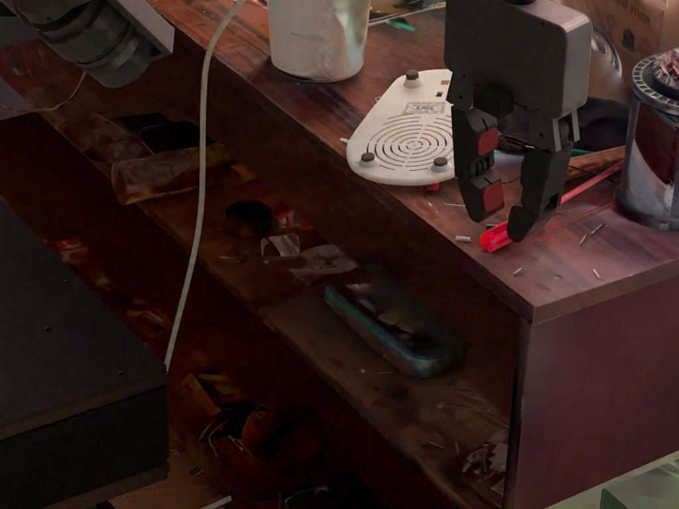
**Question:** In terms of distance from the camera, does pixel column 510, row 301 exceed the white cord seen at column 201, row 160? Answer in JSON.
**Answer:** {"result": false}

**Question:** Please verify whether the lens is less than 8m from pixel column 373, row 484. Answer in JSON.
**Answer:** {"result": true}

**Question:** How far is the plastic bottle seen at column 179, row 170 from me, looking through this camera in m? Answer in JSON.
**Answer:** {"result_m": 3.22}

**Question:** Tell me how far into the scene the dark round container seen at column 243, row 217 sits, measured from the camera. In m, please. Answer in JSON.
**Answer:** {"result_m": 3.17}

**Question:** Any idea how far the plastic bottle seen at column 179, row 170 is from the teal tray seen at column 369, row 307 in m? Answer in JSON.
**Answer:** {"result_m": 0.43}

**Question:** Is pixel column 335, row 293 farther from the camera than pixel column 630, row 390? Answer in JSON.
**Answer:** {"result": true}

**Question:** Using depth, how far is the dark round container seen at column 243, row 217 from pixel column 343, row 318 in m? Answer in JSON.
**Answer:** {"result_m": 0.27}

